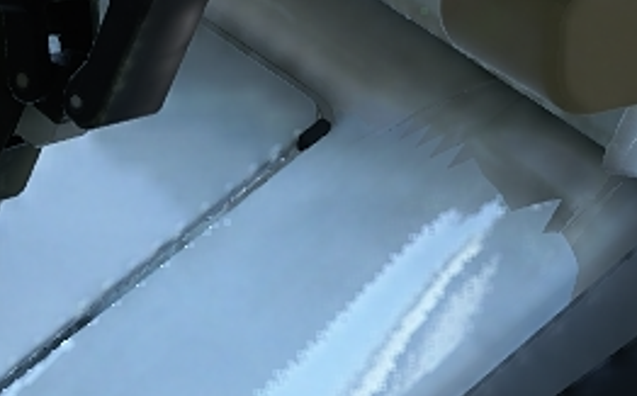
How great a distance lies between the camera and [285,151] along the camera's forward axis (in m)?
1.907

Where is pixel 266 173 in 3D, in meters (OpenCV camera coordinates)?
(-0.016, -0.007, 1.883)

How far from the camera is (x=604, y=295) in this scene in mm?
1911

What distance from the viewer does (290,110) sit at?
1899 millimetres

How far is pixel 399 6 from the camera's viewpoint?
6.235ft

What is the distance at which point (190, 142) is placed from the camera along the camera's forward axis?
188.2 centimetres

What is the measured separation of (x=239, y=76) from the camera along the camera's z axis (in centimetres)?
190.6

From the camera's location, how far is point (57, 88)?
5.391 feet

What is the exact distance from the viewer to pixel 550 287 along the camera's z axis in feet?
6.147

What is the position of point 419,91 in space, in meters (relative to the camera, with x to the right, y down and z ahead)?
(0.031, -0.032, 1.903)

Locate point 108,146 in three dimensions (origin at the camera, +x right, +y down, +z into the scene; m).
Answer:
(-0.063, -0.015, 1.873)

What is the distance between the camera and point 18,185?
1677 mm
